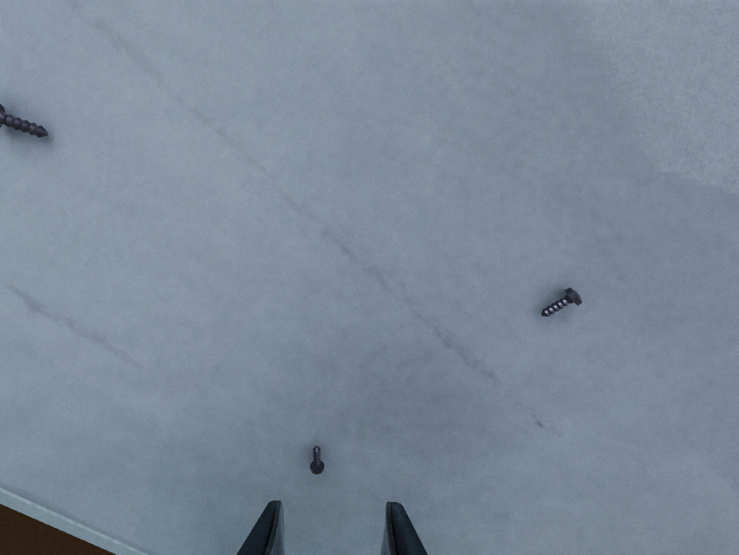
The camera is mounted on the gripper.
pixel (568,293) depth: 88 millimetres
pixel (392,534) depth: 85 millimetres
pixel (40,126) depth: 64 millimetres
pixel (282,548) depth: 87 millimetres
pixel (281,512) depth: 93 millimetres
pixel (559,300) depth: 91 millimetres
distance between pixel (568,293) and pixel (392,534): 68 millimetres
